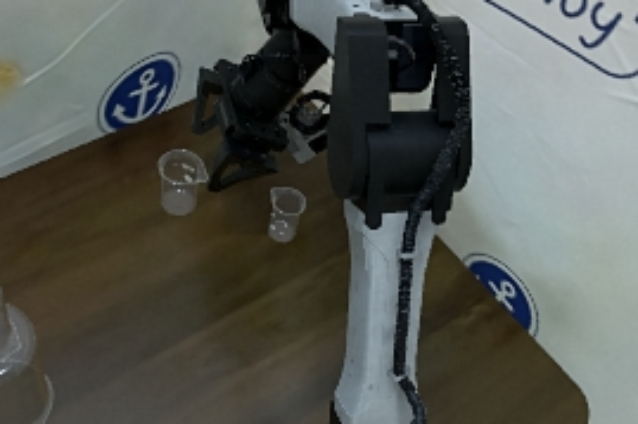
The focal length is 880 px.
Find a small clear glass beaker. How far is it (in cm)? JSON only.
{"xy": [176, 185], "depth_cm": 96.0}
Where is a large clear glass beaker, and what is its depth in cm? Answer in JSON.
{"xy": [10, 408], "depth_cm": 78.1}
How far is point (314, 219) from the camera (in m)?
1.045
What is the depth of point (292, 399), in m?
0.915
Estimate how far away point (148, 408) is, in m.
0.879
